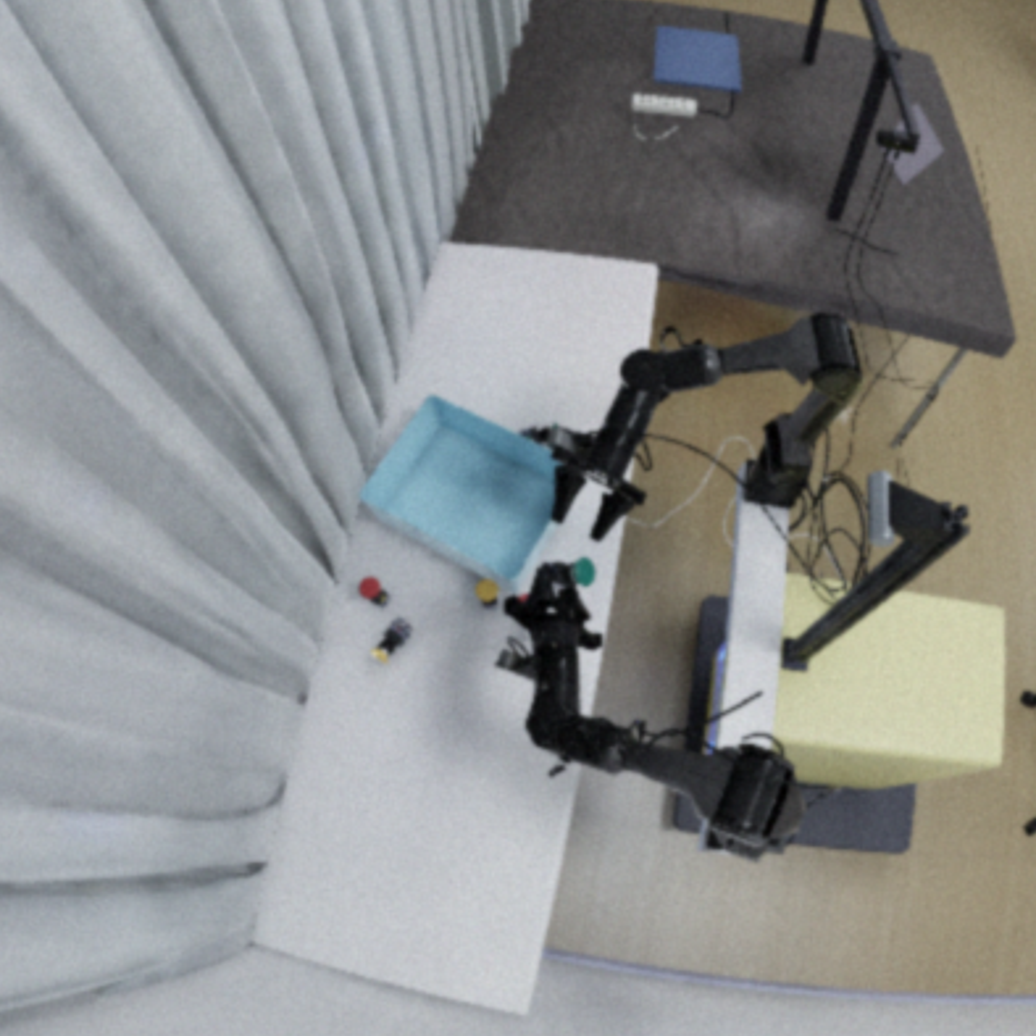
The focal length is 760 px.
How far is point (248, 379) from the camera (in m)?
0.772
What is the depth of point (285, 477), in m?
0.962
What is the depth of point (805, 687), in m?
1.188
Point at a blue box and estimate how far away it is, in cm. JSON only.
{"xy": [479, 506], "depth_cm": 136.1}
